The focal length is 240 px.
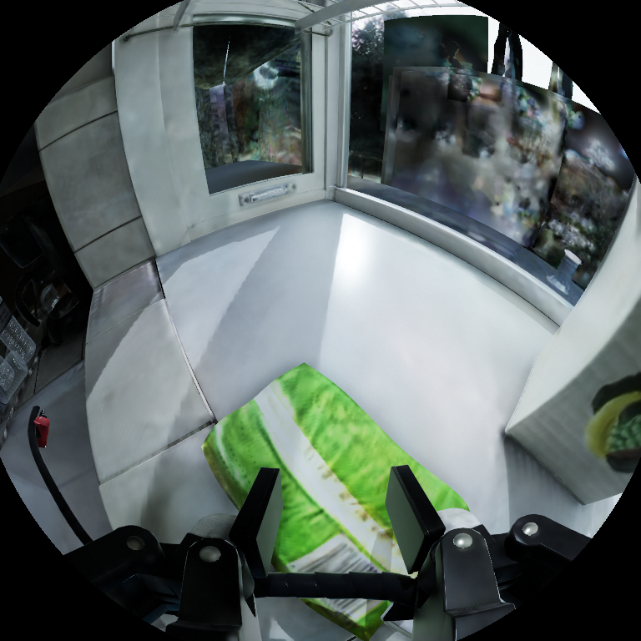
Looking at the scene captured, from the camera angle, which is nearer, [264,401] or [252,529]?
[252,529]

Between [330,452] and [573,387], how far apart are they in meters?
0.12

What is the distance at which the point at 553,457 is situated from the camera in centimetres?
8.0

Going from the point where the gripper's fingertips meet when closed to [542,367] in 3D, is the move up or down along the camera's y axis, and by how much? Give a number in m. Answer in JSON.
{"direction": "up", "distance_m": 0.031}

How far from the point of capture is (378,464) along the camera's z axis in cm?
9.5

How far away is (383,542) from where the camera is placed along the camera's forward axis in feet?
0.22

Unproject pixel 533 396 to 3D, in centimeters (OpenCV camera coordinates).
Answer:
(13.4, 4.7, 10.3)

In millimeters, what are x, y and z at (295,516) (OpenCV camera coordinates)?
(-11, 83, 78)

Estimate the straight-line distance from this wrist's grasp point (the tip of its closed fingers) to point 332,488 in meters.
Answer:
0.01

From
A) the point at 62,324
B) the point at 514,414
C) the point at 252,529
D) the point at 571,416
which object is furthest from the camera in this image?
the point at 62,324

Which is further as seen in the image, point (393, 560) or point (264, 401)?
point (264, 401)

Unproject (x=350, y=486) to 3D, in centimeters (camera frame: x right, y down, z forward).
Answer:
(1.3, 7.3, 8.8)

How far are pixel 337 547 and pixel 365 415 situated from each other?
0.07 meters

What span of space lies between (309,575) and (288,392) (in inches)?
3.66

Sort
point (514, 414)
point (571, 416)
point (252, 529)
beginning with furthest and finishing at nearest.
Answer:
point (514, 414), point (571, 416), point (252, 529)

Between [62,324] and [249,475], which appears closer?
[249,475]

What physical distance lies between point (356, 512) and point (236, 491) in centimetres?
5.5

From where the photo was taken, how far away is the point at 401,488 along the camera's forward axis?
61 millimetres

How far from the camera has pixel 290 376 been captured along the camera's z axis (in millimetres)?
135

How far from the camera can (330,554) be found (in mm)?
65

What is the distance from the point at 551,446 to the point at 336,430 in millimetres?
135

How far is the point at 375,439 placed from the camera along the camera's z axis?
4.12 inches

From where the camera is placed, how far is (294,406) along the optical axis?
0.12m

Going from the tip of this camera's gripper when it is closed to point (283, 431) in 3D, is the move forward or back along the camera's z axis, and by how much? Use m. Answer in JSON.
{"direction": "forward", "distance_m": 0.032}

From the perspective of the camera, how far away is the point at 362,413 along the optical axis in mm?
116

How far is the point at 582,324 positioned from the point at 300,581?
186mm

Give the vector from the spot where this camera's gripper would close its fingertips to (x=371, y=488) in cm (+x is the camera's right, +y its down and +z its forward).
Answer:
(1.9, 0.9, 0.9)
